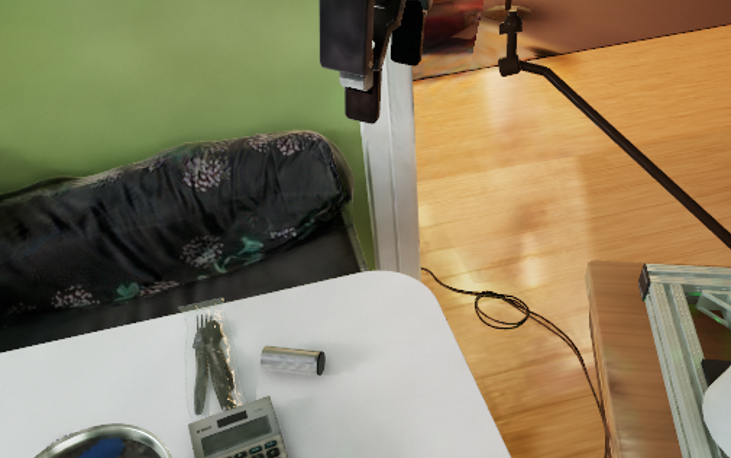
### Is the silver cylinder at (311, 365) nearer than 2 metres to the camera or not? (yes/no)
Yes

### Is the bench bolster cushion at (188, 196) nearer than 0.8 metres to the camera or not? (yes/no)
No

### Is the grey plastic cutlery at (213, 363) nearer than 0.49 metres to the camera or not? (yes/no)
No

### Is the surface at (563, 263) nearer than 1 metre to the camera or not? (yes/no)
No

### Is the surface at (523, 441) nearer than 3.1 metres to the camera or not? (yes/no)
Yes

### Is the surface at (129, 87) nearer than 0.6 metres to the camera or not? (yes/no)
No

